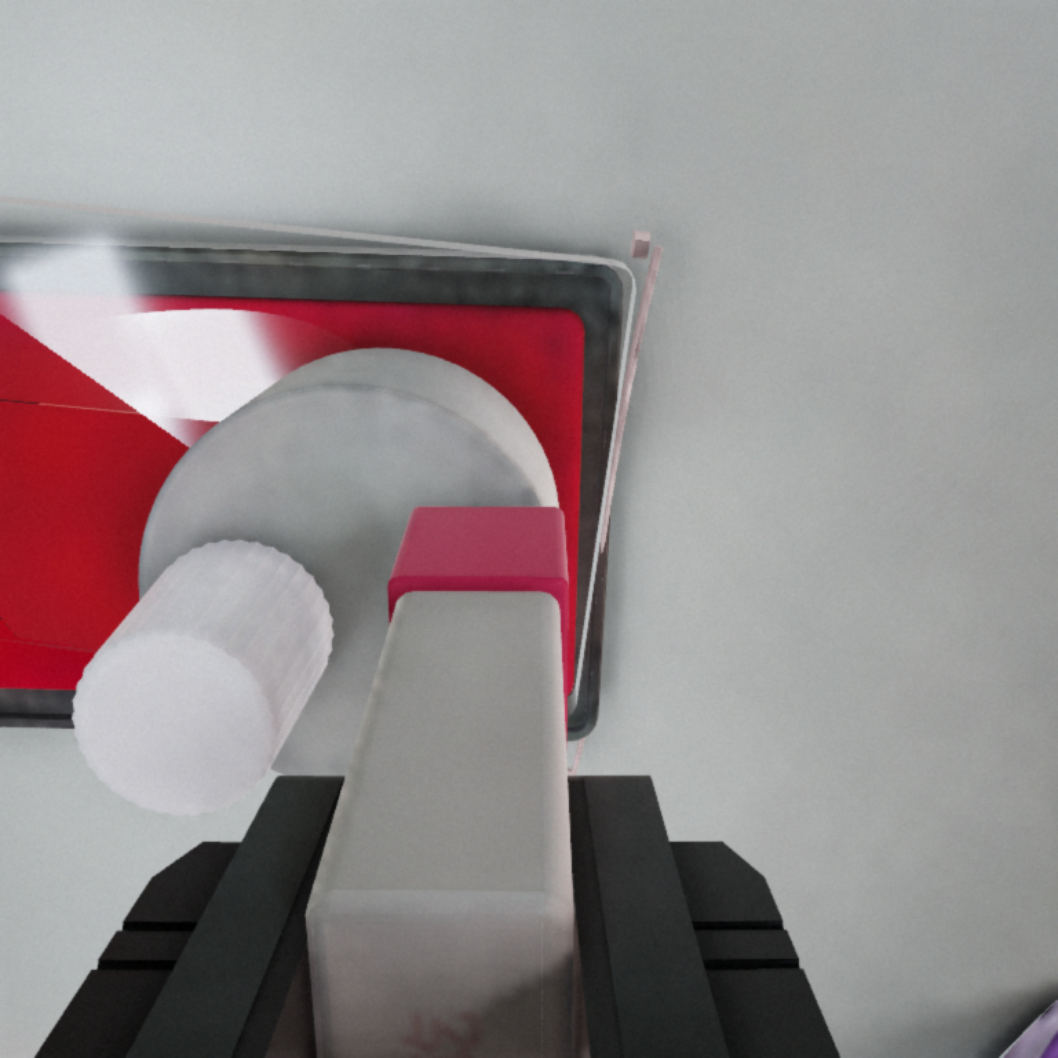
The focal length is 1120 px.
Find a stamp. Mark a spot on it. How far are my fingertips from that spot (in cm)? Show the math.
Where the fingertips would meet: pixel (464, 938), depth ≈ 8.2 cm
Stamp: pixel (401, 941), depth ≈ 6.1 cm
Forward = object depth - fingertip depth = 6.1 - 8.2 = -2.1 cm
Right of the fingertips ≈ -0.2 cm
Down from the fingertips ≈ -0.7 cm
Total distance = √(forward² + right² + down²) = √((-2.1)² + (-0.2)² + (-0.7)²) = 2.2 cm
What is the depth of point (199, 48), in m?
0.170
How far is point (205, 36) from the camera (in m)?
0.170
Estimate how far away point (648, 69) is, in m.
0.172
